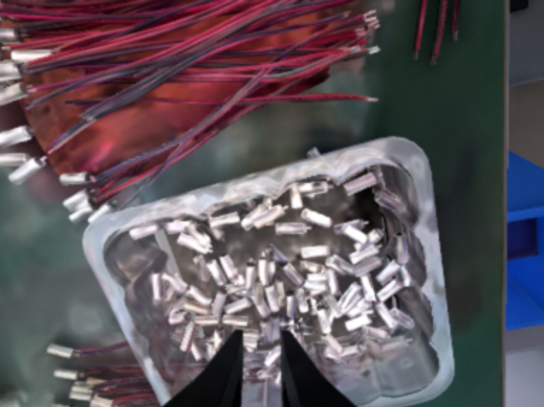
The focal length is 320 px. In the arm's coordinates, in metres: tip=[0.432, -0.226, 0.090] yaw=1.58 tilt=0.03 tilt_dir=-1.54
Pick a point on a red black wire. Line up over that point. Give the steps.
Red black wire: at (421, 10)
Going straight down, the gripper lands at: (266, 267)
Gap right in the picture ≈ 0.062 m
Gap up in the picture ≈ 0.116 m
Picture right, in the arm's axes = (cos(yaw), sin(yaw)) = (cos(1.58), sin(1.58)) = (-0.009, 1.000)
Picture up, in the arm's axes = (-sin(yaw), cos(yaw)) = (-1.000, -0.009)
Move = gap right · picture right + gap up · picture up = 0.062 · (-0.009, 1.000) + 0.116 · (-1.000, -0.009) = (-0.117, 0.061) m
Target = tip + move = (0.432, -0.226) + (-0.117, 0.061) = (0.315, -0.165) m
Distance to move = √((-0.117)² + 0.061²) = 0.132 m
Lined up before the move (within 0.02 m)? 0.132 ≥ 0.02, so no
